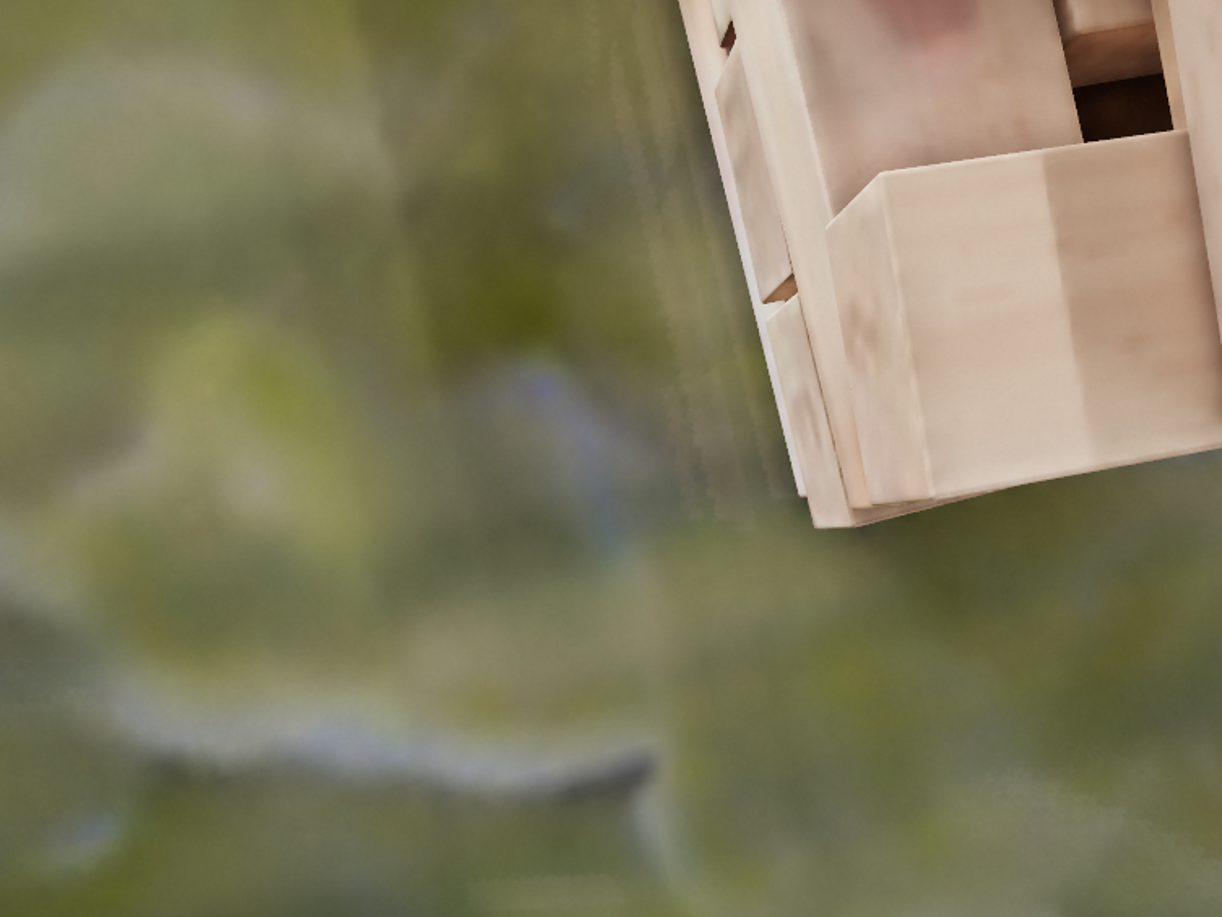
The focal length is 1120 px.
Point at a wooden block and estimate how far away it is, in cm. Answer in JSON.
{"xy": [1100, 273], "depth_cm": 8.3}
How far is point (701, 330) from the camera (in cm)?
14.0
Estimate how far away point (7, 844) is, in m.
0.132
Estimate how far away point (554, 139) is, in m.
0.137
